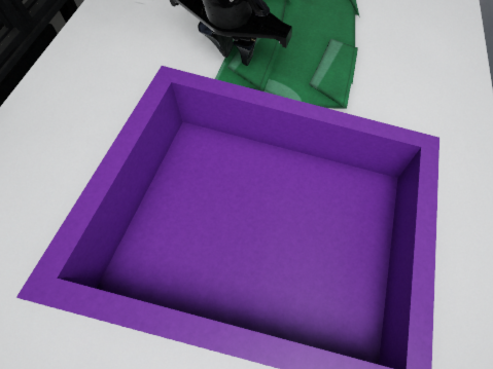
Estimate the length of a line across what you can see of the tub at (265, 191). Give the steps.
Real size ~ 34.7 cm
Edge pixels: (88, 182), (435, 273)
Size in the image = sqrt((435 - 88)**2 + (273 - 182)**2) = 359 px
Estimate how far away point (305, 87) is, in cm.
52.8
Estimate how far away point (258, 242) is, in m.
0.404
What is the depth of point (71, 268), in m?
0.309
